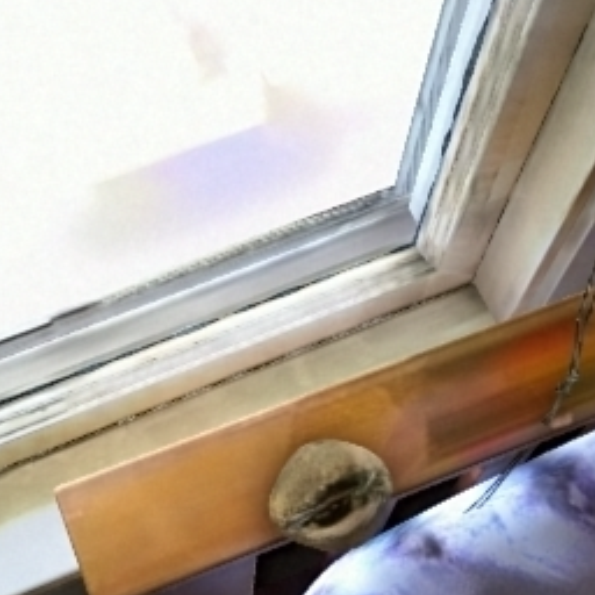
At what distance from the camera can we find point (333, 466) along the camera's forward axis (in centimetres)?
56.0

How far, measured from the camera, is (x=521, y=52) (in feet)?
1.980

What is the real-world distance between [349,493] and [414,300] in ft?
1.084

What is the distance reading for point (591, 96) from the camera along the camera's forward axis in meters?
0.631

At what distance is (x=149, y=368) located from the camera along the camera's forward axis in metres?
0.787

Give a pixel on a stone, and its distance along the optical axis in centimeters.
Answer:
(321, 486), 55.4 centimeters

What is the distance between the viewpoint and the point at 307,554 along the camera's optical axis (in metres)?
1.294

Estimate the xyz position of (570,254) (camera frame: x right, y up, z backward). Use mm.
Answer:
(170, 26, -745)

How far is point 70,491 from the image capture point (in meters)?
0.577

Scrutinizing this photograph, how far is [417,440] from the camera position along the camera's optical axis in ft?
1.961

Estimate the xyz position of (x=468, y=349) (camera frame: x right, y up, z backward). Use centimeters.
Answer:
(8.9, -2.7, -62.0)

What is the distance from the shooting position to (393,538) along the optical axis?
28.26 inches
